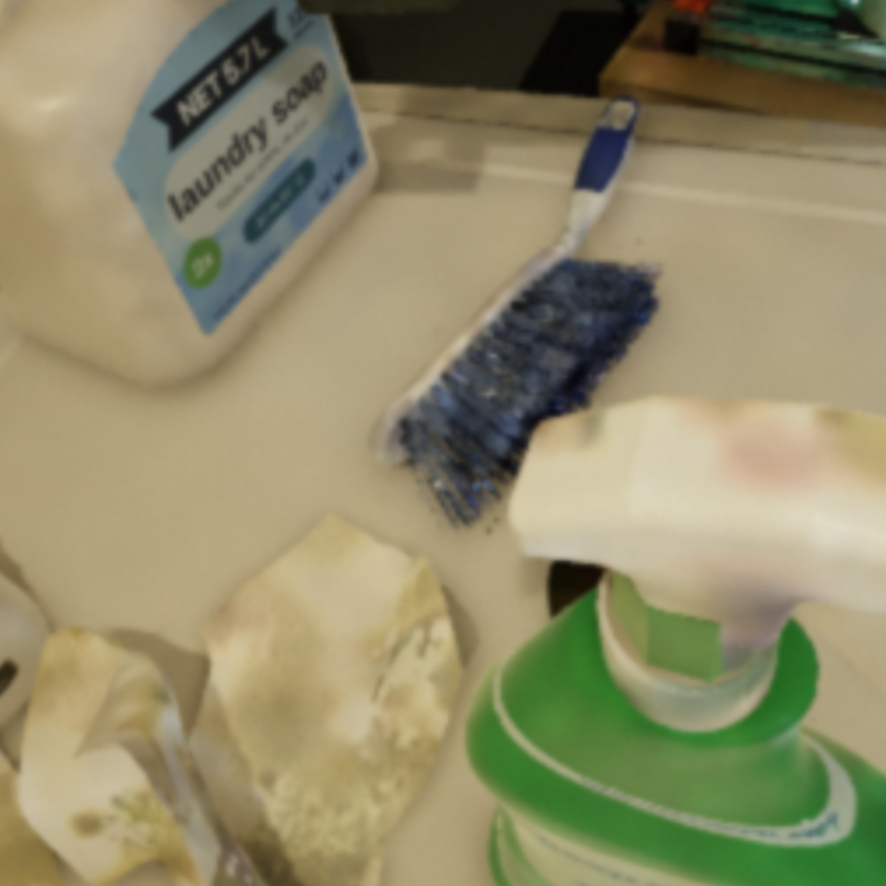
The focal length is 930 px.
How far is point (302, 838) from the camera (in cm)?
34.4
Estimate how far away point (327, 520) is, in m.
0.43
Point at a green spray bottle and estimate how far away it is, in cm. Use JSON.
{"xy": [611, 877], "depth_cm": 23.7}
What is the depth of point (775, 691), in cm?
16.7
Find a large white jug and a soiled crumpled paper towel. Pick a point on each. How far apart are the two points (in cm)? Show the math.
Large white jug: at (169, 85), depth ~ 43.0 cm
Soiled crumpled paper towel: at (362, 628), depth ~ 39.7 cm
Offset across the image ~ 25.8 cm
Depth offset = 43.0 - 39.7 = 3.3 cm
Total distance = sqrt(offset across the image**2 + depth offset**2) = sqrt(25.8**2 + 3.3**2) = 26.0 cm
